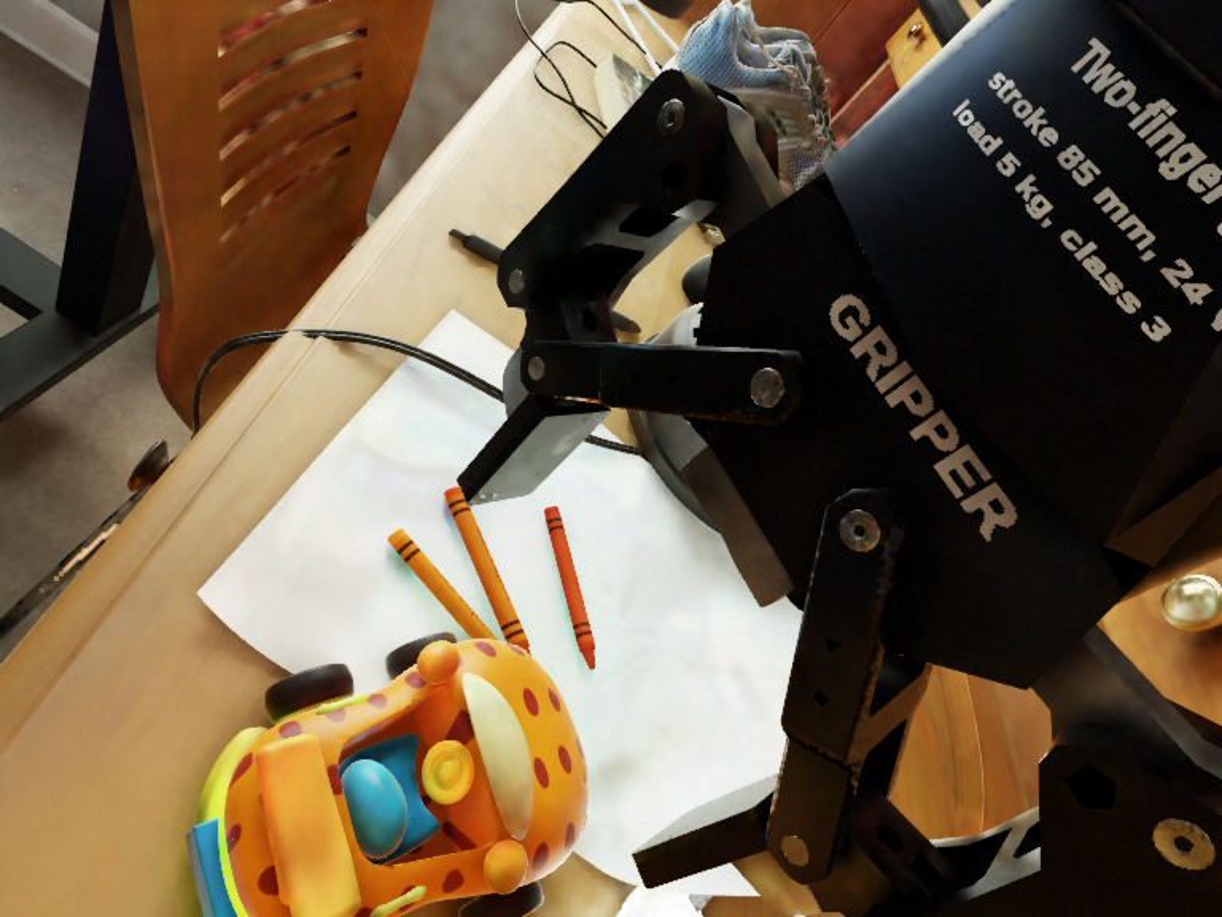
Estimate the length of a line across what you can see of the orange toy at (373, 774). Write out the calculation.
True size ≈ 11.6 cm
Edge pixels: (210, 774), (588, 774)
Size in pixels = 588 - 210 = 378 px
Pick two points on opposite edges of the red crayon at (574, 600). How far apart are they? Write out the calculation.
True size ≈ 8.2 cm
Edge pixels: (550, 506), (592, 670)
Size in pixels = √((592 - 550)² + (670 - 506)²) = 169 px
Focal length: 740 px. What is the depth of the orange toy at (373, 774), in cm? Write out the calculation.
Depth = focal length · true size / size in pixels = 740 · 11.6 / 378 = 22.7 cm
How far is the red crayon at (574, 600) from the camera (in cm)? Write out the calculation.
Depth = focal length · true size / size in pixels = 740 · 8.2 / 169 = 35.9 cm
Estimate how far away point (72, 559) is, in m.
0.736
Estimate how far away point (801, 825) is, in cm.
12.1
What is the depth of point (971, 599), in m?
0.103
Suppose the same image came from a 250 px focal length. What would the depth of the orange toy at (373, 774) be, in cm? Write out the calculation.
Depth = focal length · true size / size in pixels = 250 · 11.6 / 378 = 7.7 cm
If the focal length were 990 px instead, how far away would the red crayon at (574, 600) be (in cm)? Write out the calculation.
Depth = focal length · true size / size in pixels = 990 · 8.2 / 169 = 48.0 cm
